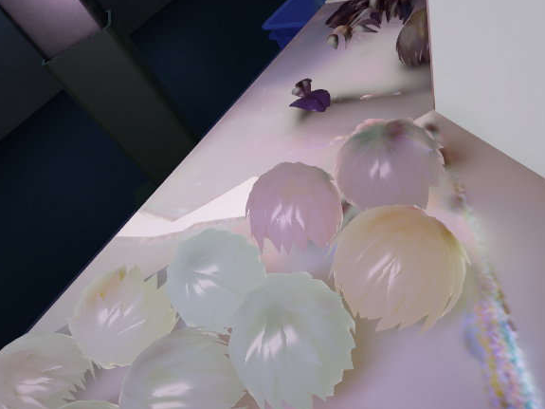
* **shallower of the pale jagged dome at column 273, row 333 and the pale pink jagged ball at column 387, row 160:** The pale jagged dome
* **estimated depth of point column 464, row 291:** 7.8 inches
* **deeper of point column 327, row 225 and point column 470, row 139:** Point column 470, row 139
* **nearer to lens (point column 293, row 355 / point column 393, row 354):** Point column 293, row 355
